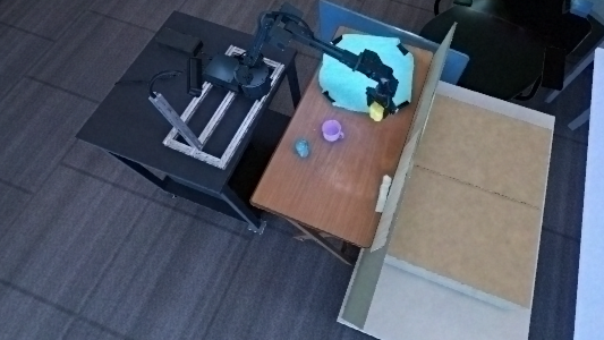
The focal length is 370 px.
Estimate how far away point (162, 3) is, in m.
2.203
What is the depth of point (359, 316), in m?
0.757
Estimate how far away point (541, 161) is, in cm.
103.1
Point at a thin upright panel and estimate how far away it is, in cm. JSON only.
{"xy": [401, 176], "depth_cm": 91.4}
